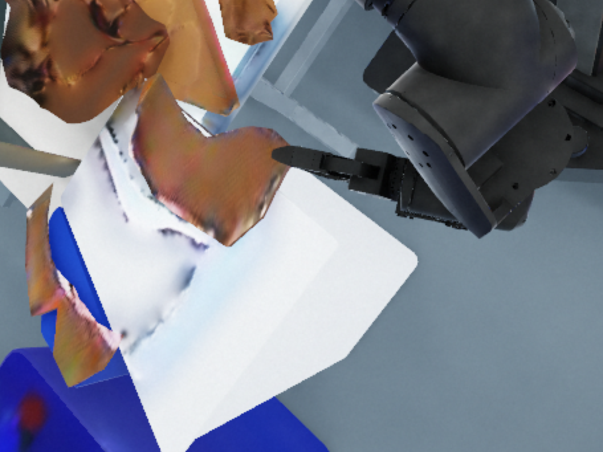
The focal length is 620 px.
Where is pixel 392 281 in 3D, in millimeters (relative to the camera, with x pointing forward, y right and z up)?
(1472, 212, -130)

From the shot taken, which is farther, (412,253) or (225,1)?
(412,253)

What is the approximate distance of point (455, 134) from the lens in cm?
39.6

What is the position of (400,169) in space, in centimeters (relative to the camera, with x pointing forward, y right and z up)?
(77.5, 12.2, 7.0)

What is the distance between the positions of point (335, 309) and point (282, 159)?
1.405 feet

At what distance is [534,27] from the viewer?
0.385 meters

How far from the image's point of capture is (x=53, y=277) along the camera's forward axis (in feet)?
3.310

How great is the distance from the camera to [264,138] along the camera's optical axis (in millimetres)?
881

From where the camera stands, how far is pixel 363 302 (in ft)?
4.421

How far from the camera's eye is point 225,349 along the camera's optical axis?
903 millimetres

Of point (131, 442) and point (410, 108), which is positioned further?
point (131, 442)

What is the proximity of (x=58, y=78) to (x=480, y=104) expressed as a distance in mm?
747

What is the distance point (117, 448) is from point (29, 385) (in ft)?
0.687

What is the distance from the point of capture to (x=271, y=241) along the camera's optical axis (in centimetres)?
88.6

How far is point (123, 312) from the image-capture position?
97.2cm

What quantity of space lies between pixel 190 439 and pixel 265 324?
0.697ft

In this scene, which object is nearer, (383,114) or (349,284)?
(383,114)
